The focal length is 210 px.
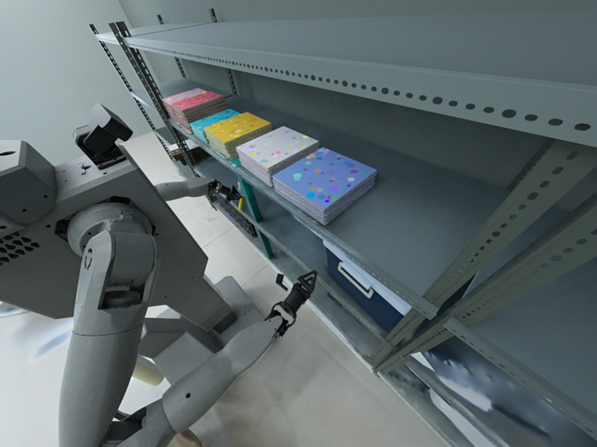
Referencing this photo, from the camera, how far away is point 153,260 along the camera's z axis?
1.502ft

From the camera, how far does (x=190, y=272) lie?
2.532 feet

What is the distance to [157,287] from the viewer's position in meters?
0.706

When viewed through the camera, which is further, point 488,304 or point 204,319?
point 204,319

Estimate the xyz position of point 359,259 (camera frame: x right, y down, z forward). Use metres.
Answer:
(0.185, 0.107, 0.621)

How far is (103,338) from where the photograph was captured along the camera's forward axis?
1.292 ft

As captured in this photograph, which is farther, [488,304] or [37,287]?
[37,287]

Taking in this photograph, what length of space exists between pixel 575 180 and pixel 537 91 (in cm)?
11.3

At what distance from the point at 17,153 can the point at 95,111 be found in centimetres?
17.1

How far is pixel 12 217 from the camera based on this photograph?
37.3cm

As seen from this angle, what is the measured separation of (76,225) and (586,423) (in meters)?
1.064

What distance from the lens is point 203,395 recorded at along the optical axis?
1.613ft

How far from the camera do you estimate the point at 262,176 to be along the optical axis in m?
0.896

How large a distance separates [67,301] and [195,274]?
327 millimetres

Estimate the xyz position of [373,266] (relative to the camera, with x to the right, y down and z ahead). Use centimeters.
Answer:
(22.0, 12.4, 60.1)

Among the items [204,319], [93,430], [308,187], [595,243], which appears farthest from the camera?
[204,319]

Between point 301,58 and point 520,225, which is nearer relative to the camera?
point 520,225

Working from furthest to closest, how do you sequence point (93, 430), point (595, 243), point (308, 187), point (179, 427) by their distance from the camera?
point (308, 187)
point (179, 427)
point (93, 430)
point (595, 243)

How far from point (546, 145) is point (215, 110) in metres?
1.599

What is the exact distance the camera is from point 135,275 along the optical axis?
1.426 ft

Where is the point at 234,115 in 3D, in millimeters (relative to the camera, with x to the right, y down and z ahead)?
(-407, -693, 1319)

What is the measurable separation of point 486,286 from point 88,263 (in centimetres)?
77.2

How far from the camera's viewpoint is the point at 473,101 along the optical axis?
24.3cm
